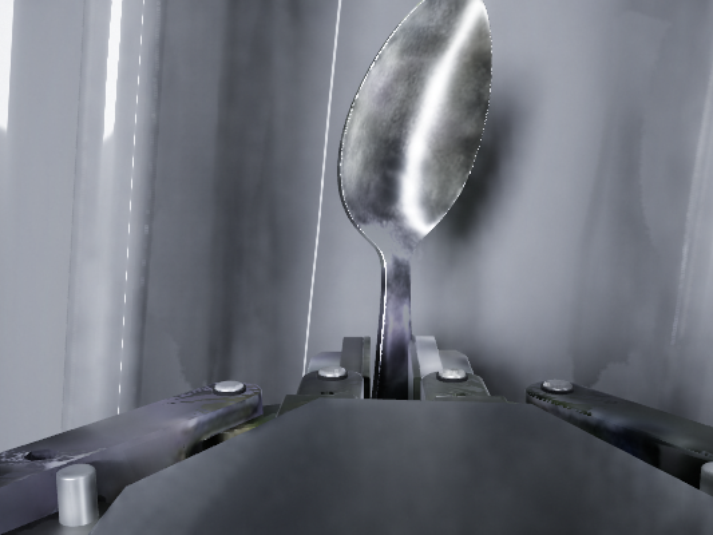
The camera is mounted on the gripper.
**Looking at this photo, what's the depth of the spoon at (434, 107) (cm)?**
19 centimetres

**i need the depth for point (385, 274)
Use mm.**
187 millimetres

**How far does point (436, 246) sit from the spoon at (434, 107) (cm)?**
7 centimetres

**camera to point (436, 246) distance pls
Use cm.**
25 centimetres

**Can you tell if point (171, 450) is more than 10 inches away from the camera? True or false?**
false

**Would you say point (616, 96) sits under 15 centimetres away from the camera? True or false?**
false

